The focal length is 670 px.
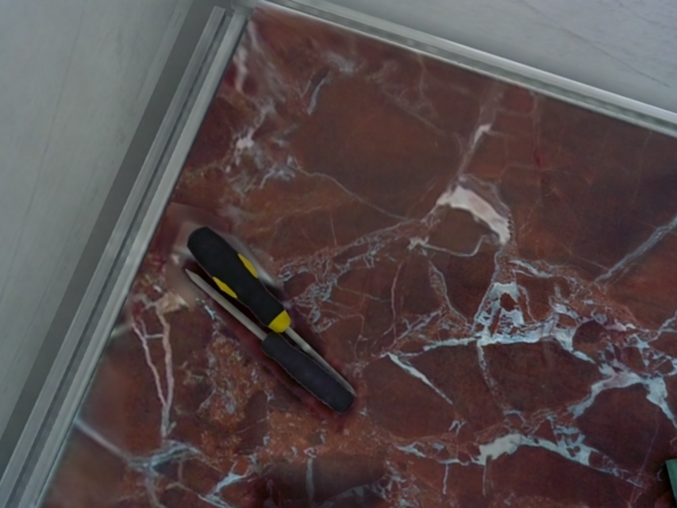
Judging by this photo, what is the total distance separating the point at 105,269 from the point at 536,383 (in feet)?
1.120

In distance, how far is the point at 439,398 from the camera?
1.643 feet

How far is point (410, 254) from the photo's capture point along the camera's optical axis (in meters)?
0.529

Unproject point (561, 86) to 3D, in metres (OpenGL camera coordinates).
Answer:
(0.195, 0.146, -0.586)

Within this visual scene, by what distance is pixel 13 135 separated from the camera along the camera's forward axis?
394 millimetres

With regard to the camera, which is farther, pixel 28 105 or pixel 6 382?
pixel 6 382

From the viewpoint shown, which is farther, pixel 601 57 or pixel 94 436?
pixel 601 57

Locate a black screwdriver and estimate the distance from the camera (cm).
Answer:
(340,403), 47.4 cm

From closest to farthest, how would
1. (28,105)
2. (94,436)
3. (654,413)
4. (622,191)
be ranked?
(28,105), (94,436), (654,413), (622,191)

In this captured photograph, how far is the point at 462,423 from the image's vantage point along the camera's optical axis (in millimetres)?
497

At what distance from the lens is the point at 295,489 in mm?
475

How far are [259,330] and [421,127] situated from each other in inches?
8.53

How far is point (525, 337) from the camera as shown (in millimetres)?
519

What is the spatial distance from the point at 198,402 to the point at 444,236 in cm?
22.8

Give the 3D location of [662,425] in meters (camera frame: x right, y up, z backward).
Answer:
(0.246, -0.130, -0.510)

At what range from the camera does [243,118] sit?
1.801ft

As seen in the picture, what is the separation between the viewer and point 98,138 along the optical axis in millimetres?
516

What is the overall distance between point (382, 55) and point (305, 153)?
0.114m
